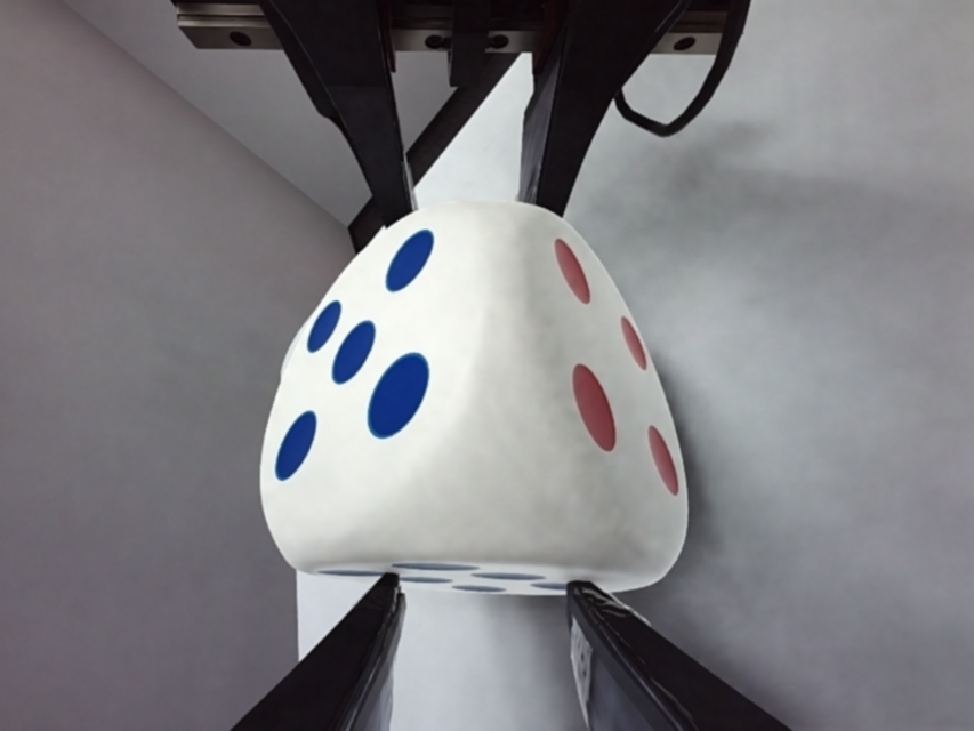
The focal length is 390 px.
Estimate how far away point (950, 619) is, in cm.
7.3
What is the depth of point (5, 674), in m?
0.344
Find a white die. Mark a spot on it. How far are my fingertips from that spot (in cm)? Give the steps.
Where the fingertips would meet: at (483, 590), depth ≈ 8.2 cm
White die: at (536, 479), depth ≈ 5.3 cm
Forward = object depth − fingertip depth = 5.3 − 8.2 = -2.9 cm
Right of the fingertips ≈ 0.5 cm
Down from the fingertips ≈ -3.2 cm
Distance = √(forward² + right² + down²) = √((-2.9)² + 0.5² + (-3.2)²) = 4.3 cm
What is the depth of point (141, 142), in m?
1.380
